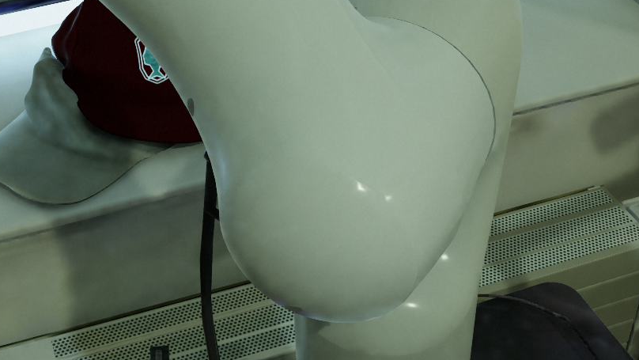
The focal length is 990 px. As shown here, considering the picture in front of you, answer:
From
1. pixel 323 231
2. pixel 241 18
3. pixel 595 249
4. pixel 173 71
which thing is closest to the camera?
pixel 323 231

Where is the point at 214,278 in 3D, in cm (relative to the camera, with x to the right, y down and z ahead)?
(-12.3, 11.6, 116.4)

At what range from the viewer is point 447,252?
557mm

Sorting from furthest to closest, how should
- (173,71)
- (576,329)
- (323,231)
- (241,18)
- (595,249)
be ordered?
(595,249) → (576,329) → (173,71) → (241,18) → (323,231)

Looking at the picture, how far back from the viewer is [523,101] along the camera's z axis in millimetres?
1154

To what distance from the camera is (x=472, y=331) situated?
591 millimetres

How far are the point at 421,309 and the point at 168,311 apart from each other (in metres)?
0.640

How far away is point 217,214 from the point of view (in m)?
0.504

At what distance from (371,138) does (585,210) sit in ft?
3.014

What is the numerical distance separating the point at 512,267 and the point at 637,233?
17.6cm

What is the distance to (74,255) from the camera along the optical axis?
41.91 inches

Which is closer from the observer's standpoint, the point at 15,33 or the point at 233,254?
the point at 233,254

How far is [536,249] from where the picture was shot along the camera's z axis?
1.217 m

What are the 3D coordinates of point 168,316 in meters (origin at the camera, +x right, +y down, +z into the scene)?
(-0.173, 0.155, 1.133)

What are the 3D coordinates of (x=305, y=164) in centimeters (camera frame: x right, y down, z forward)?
(-0.6, -0.6, 40.6)

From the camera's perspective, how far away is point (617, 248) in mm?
1218

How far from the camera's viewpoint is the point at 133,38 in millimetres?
1100

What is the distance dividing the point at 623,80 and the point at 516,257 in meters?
0.248

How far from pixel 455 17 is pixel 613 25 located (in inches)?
33.86

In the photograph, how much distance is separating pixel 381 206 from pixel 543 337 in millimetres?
567

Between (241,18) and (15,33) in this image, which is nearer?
(241,18)

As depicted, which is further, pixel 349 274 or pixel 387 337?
pixel 387 337

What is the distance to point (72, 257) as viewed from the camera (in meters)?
1.065
